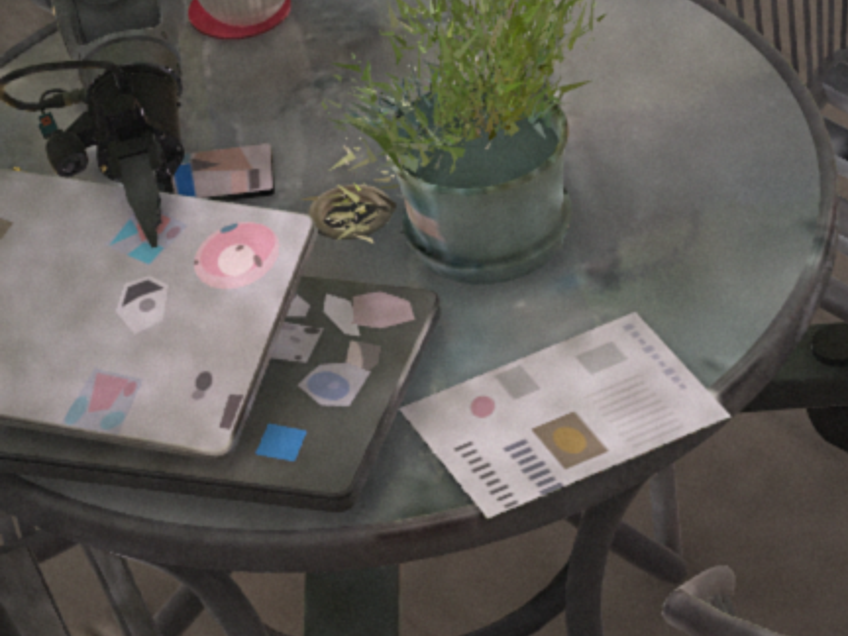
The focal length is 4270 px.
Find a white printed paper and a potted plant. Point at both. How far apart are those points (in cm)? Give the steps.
White printed paper: at (542, 438), depth ≈ 321.4 cm
Potted plant: at (479, 163), depth ≈ 334.9 cm
Gap in the image plane ≈ 21.9 cm
Depth gap = 334.9 − 321.4 = 13.5 cm
Total distance = √(gap in the image plane² + depth gap²) = √(21.9² + 13.5²) = 25.7 cm
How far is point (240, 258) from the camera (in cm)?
325.3
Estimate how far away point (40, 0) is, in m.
3.458
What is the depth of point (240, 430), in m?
3.177
